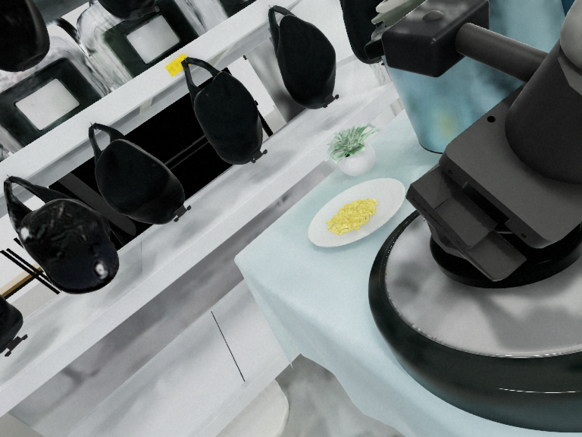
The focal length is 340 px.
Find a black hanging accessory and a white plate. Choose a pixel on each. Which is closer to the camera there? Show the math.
Black hanging accessory: at (78, 268), depth: about 73.1 cm
White plate: at (317, 229), depth: about 51.2 cm
Depths: 51.2 < 73.1
Closer: white plate
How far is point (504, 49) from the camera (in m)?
0.160
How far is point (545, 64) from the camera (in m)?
0.139
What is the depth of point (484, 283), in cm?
23.1
